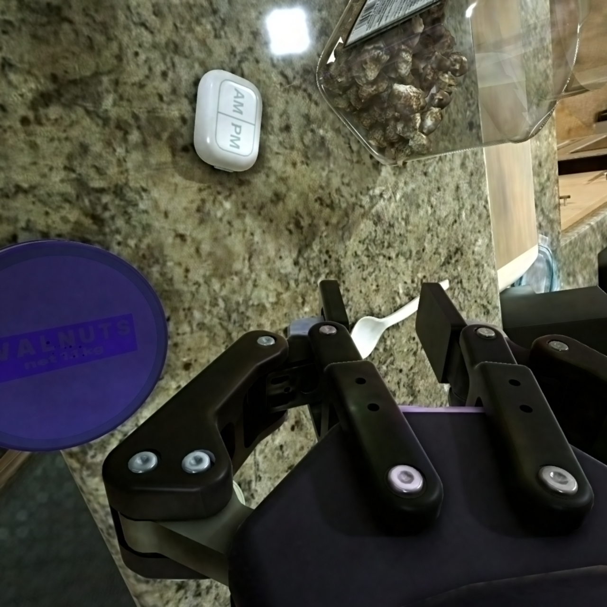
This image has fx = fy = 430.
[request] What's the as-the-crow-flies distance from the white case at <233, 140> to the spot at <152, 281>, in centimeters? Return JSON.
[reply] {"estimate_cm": 10.5}
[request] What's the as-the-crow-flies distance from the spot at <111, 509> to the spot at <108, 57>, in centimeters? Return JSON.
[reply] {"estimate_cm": 25.9}
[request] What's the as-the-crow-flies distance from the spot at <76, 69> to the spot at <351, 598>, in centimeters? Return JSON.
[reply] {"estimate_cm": 28.2}
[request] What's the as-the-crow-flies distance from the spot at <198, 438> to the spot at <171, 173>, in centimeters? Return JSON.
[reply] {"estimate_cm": 23.3}
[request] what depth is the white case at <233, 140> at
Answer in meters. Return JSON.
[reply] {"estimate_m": 0.281}
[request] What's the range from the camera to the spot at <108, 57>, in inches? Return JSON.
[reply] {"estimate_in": 9.9}
